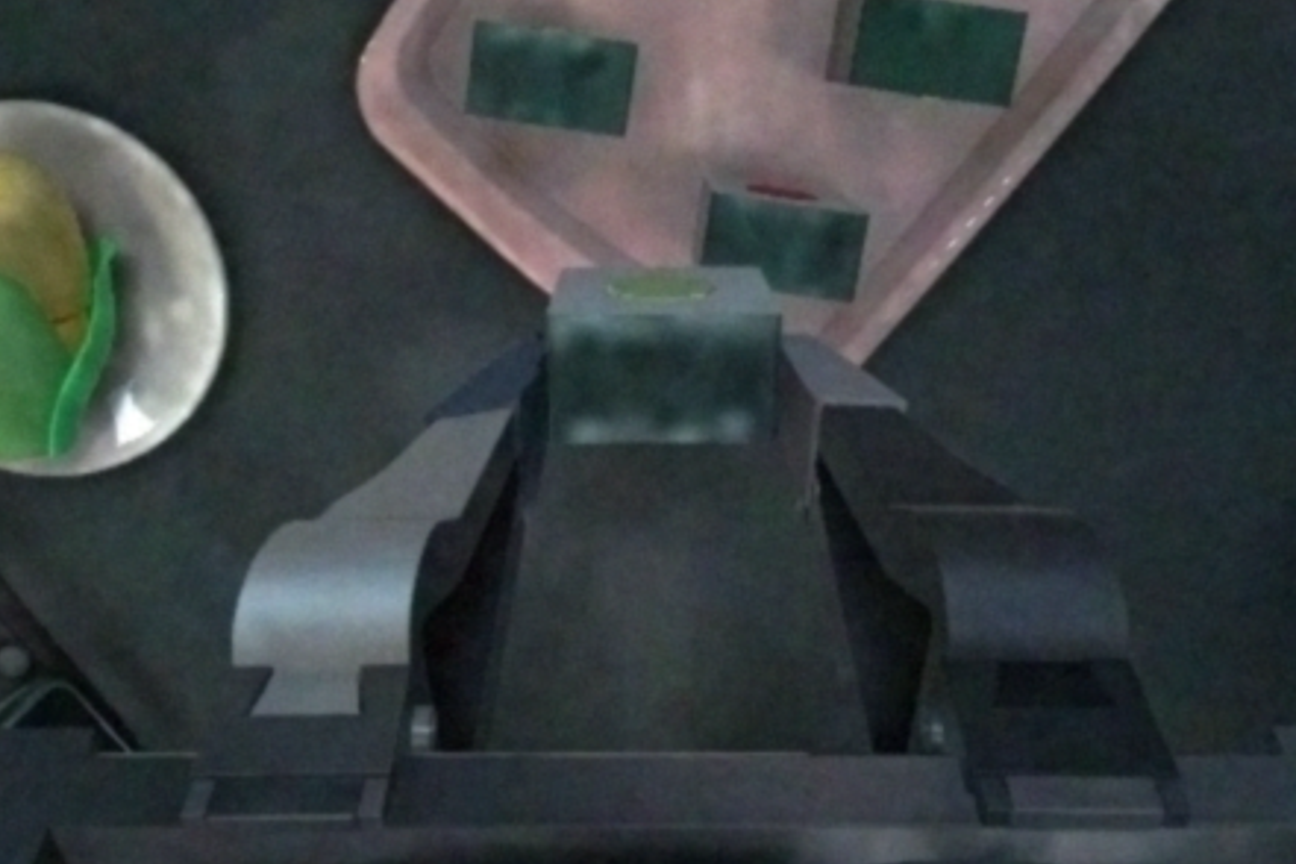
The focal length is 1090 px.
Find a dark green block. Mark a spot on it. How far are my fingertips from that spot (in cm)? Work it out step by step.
Where the fingertips would meet: at (662, 359), depth: about 18.8 cm
Dark green block: at (627, 327), depth: about 17.0 cm
Ahead = object depth - fingertip depth = 17.0 - 18.8 = -1.8 cm
Right of the fingertips: about -0.6 cm
Down from the fingertips: about -0.6 cm
Total distance = sqrt(ahead^2 + right^2 + down^2) = sqrt((-1.8)^2 + (-0.6)^2 + (-0.6)^2) = 2.0 cm
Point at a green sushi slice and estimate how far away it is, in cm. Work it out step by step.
Pixel: (539, 63)
Opposite edges: (470, 66), (631, 89)
Span in pixels = sqrt((631 - 470)^2 + (89 - 66)^2) = 163 px
Real span: about 3.6 cm
Distance = focal length * real span / span in pixels = 1090 * 3.6 / 163 = 24.1 cm
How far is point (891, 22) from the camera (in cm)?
24.0
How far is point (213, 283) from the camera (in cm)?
28.2
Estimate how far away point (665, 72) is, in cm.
27.9
